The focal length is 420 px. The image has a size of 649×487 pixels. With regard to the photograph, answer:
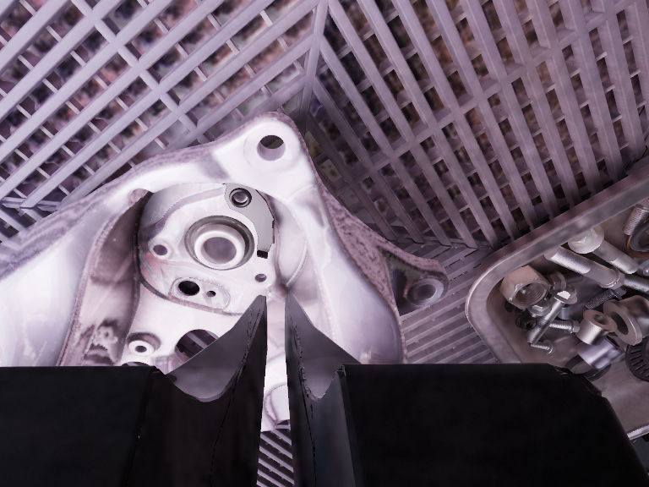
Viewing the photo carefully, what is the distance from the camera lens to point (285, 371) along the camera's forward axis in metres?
0.223

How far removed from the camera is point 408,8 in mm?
194

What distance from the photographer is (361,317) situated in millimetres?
171

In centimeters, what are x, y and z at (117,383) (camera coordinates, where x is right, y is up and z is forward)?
(-1.6, -1.1, 3.1)

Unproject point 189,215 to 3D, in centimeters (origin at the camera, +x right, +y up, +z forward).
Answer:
(-6.8, 1.4, 20.5)

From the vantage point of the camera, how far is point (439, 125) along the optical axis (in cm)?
22.9

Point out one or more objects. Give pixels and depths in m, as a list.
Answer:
- black slotted ring (630, 347): 0.340 m
- long silver bolt (557, 297): 0.296 m
- short collar (599, 325): 0.312 m
- metal spacer collar (646, 320): 0.301 m

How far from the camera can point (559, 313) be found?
1.037ft

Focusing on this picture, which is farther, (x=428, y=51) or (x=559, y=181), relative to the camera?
(x=559, y=181)

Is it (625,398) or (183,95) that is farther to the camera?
(625,398)

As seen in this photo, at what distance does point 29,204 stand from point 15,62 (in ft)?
0.234

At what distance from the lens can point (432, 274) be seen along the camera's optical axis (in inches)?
8.54

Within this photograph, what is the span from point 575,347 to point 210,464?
362mm

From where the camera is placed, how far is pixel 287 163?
17.2cm

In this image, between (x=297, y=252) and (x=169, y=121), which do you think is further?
(x=297, y=252)

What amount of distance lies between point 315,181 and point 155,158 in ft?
0.224

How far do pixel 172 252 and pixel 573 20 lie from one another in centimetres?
22.7

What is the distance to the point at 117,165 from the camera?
21.0 cm
